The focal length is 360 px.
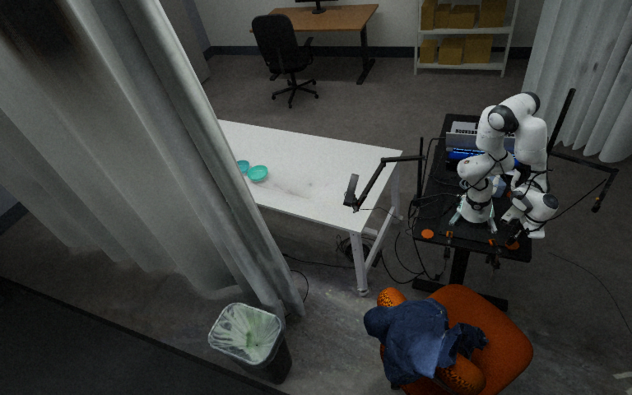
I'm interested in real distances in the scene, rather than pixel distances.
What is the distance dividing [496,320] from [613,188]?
1.966m

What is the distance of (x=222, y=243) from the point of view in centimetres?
204.6

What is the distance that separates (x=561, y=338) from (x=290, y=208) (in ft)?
5.937

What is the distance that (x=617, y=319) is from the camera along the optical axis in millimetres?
2186

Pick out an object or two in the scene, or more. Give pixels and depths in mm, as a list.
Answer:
- waste bin (247, 334): 2154 mm
- blue denim jacket (410, 327): 1308 mm

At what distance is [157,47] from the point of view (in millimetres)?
1131

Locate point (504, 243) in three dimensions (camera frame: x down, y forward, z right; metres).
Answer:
(0.235, 1.821, 0.953)

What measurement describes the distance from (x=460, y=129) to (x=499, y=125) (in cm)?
97.9

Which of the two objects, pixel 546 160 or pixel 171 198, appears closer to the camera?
pixel 546 160

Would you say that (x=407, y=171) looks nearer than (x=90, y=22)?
No

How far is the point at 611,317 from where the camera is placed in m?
2.202

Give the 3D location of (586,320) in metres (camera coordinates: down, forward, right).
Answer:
(0.754, 2.213, 1.657)

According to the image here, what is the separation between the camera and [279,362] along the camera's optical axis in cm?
208.1

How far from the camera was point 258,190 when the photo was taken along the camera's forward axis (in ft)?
8.012

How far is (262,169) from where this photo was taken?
101.27 inches

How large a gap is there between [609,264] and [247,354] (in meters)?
2.433

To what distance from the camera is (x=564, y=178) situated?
3.014 meters

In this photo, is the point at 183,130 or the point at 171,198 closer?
the point at 183,130
